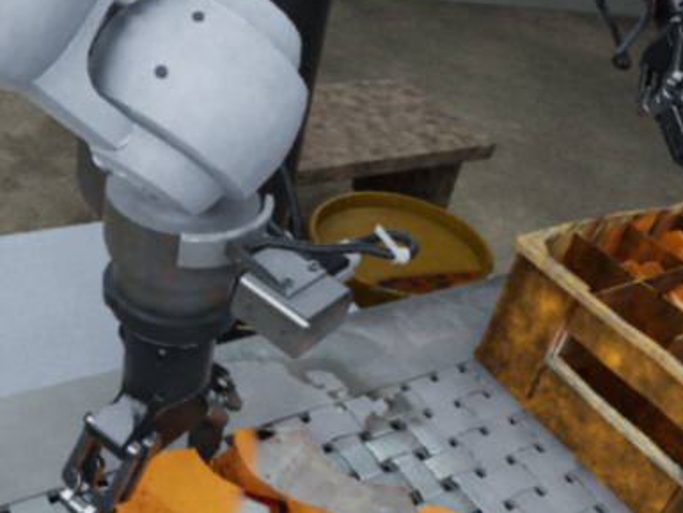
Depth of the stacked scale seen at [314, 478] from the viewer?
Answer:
about 549mm
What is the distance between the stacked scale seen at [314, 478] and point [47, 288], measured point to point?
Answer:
about 470mm
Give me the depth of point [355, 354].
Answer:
about 734mm
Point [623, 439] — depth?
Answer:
about 645mm
